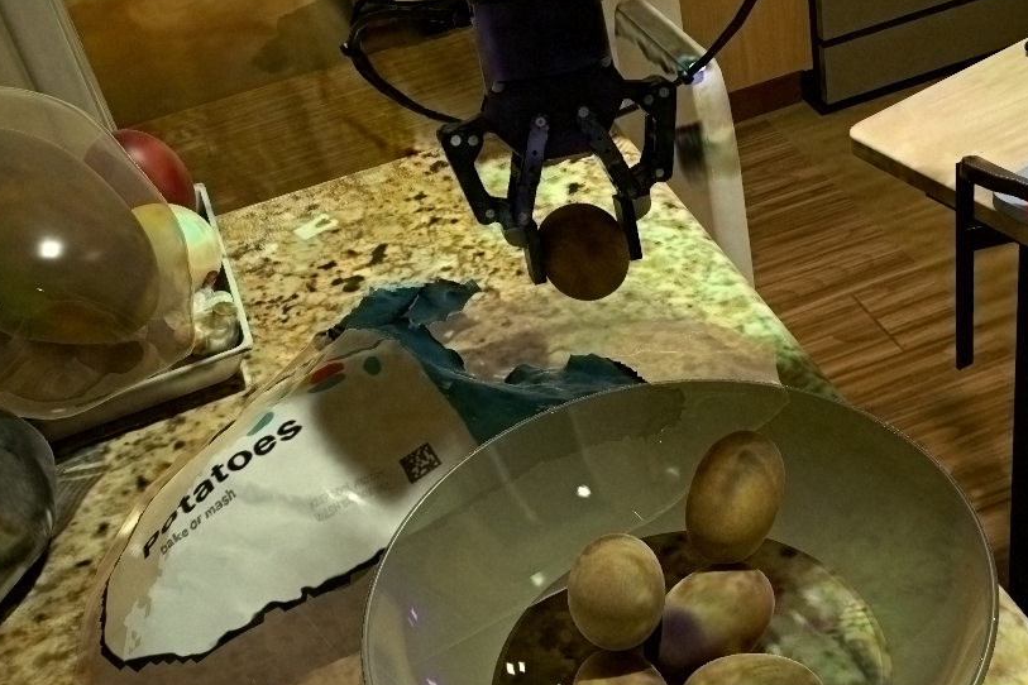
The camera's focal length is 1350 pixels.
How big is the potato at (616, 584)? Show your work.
Actual size ≈ 6.2 cm
Opposite edges: (616, 533), (616, 650)
Size in pixels = 650 - 533 = 117 px
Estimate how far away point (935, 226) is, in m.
2.57
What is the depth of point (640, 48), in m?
2.14
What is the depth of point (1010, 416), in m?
2.13
